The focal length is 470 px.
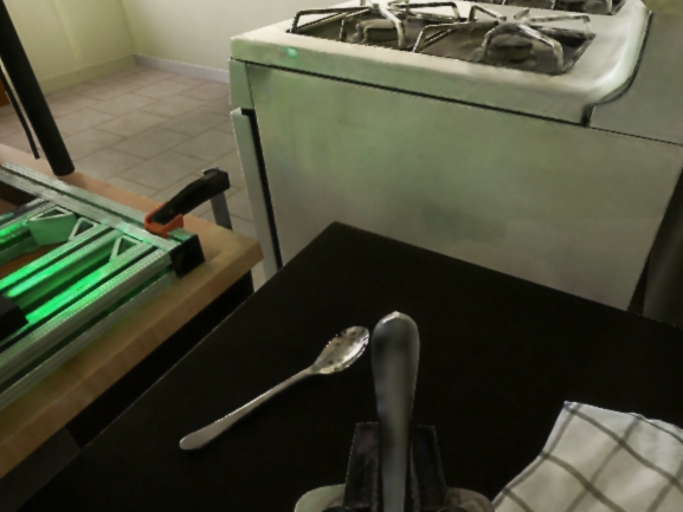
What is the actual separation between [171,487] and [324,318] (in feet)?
0.616

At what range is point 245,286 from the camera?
641mm

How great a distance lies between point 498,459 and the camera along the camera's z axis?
0.356m

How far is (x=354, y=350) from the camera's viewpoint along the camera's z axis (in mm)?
439

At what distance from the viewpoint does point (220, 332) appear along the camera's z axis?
1.580 ft

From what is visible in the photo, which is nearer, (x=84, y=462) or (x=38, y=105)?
(x=84, y=462)

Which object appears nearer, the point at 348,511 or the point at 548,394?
the point at 348,511

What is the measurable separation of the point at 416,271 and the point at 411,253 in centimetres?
3.2

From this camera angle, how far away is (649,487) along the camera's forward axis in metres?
0.293

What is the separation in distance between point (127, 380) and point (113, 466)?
0.519ft

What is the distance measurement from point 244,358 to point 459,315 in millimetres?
211

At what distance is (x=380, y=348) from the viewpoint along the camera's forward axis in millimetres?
138

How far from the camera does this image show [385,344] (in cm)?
13.7

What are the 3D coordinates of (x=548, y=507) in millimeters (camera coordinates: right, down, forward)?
(138, 165, 309)

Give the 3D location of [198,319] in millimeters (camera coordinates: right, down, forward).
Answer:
(-164, 74, 589)

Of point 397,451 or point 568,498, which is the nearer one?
point 397,451

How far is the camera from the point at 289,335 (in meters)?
0.471
